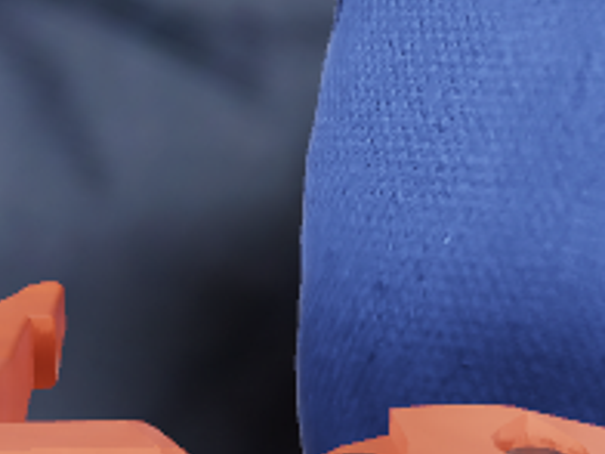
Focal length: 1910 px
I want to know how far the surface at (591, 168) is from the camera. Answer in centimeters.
18.0 centimeters
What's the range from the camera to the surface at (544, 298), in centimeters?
18.1 centimeters
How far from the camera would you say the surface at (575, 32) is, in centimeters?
18.4 centimeters
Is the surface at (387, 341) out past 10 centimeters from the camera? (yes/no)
yes
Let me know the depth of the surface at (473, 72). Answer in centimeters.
19.0 centimeters
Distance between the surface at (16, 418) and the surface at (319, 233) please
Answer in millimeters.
45 millimeters
